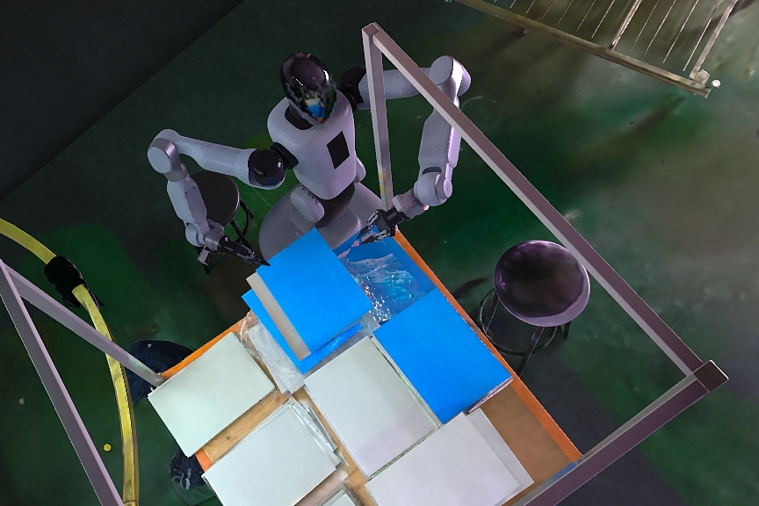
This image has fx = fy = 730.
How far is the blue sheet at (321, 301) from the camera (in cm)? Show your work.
Actual size: about 35.3 cm
Opposite edges: (283, 249), (343, 330)
Size in pixels = sqrt((343 - 283)^2 + (330 - 249)^2) = 101 px
Depth = focal length * actual size / size in pixels = 730 * 35.3 / 101 = 255.1 cm
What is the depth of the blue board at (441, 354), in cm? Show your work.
Actual size: about 35.4 cm
Opposite edges: (406, 308), (476, 400)
Size in pixels = sqrt((476 - 406)^2 + (400 - 308)^2) = 116 px
Depth = focal length * actual size / size in pixels = 730 * 35.4 / 116 = 222.8 cm
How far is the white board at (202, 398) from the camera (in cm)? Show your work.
Actual size: about 35.3 cm
Opposite edges: (167, 427), (252, 360)
Size in pixels = sqrt((252 - 167)^2 + (427 - 360)^2) = 108 px
Depth = focal length * actual size / size in pixels = 730 * 35.3 / 108 = 238.6 cm
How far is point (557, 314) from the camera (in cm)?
247.7
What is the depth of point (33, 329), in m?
1.458
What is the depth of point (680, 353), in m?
1.249
